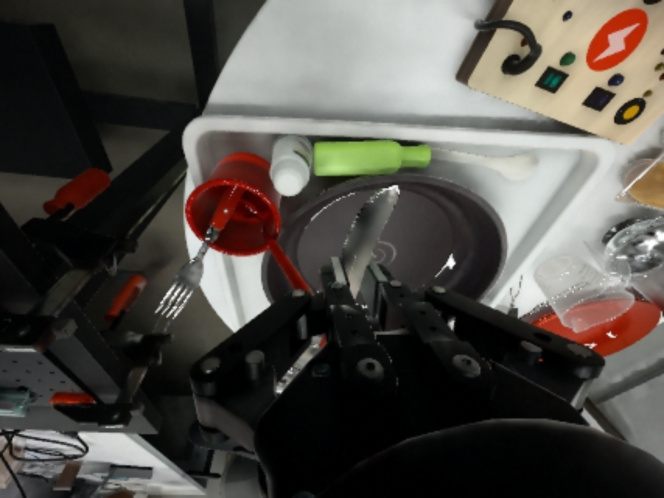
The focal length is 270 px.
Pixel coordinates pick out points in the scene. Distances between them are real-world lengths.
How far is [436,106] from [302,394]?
0.300 m

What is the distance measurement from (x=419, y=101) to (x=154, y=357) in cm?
47.5

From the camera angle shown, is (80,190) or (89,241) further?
(80,190)

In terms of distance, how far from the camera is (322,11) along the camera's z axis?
0.737ft

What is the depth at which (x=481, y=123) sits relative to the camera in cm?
29.5

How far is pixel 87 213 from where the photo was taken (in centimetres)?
37.9

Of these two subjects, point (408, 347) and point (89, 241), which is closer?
point (408, 347)

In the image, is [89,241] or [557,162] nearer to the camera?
[89,241]

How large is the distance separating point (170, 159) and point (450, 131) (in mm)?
552

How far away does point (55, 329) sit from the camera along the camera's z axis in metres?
0.201

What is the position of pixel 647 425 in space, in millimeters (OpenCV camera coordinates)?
(1276, 718, 1173)

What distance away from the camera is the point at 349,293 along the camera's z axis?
0.394 feet

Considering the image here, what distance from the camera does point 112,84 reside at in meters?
0.846

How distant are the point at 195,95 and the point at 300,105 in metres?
0.841

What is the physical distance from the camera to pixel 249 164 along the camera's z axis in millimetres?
273

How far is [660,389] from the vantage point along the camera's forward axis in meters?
1.144

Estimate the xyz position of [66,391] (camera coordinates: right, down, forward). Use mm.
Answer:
(-343, 183, 325)
